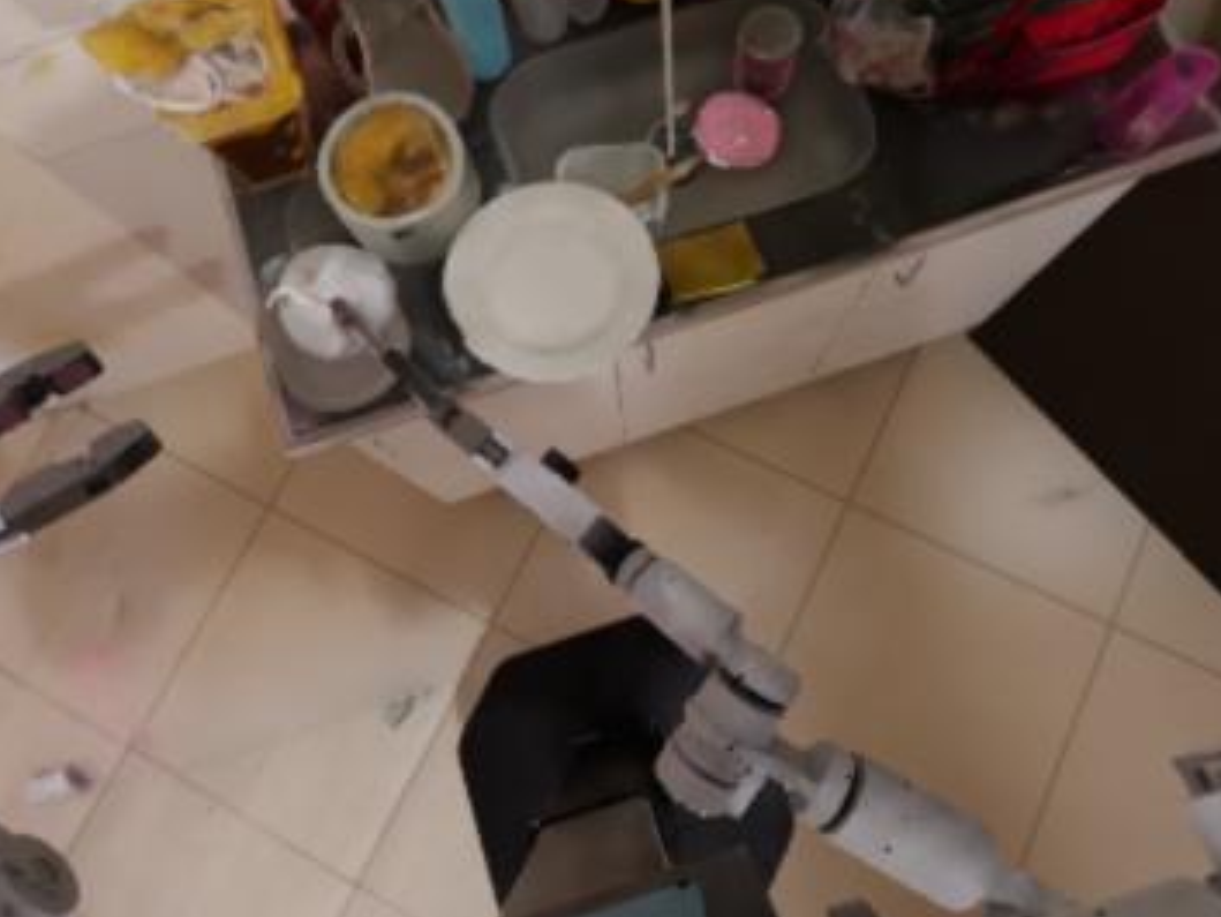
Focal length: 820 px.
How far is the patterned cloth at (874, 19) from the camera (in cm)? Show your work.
Physical size ≈ 13.3 cm
Edge pixels: (826, 14), (933, 27)
Size in pixels = √((933 - 826)² + (27 - 14)²) = 108 px
Distance = focal length · physical size / size in pixels = 820 · 13.3 / 108 = 101.0 cm
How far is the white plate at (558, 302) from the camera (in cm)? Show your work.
Physical size ≈ 24.9 cm
Edge pixels: (457, 323), (649, 238)
Size in pixels = √((649 - 457)² + (323 - 238)²) = 210 px
Distance = focal length · physical size / size in pixels = 820 · 24.9 / 210 = 97.2 cm
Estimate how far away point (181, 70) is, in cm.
92.8
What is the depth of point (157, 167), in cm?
125.5
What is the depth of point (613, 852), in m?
0.70
